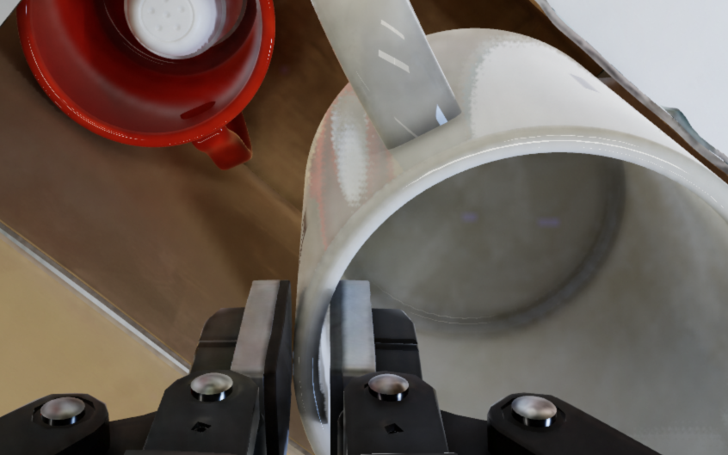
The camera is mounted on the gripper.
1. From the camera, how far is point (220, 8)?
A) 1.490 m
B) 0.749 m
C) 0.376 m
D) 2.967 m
C
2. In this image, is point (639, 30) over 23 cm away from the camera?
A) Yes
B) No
A
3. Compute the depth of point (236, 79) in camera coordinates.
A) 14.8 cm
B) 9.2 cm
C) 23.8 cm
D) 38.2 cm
D
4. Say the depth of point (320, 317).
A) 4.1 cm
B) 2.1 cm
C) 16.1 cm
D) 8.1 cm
C
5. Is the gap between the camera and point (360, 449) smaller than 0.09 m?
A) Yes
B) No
B
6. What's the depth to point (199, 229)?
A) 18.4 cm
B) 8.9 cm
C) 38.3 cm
C
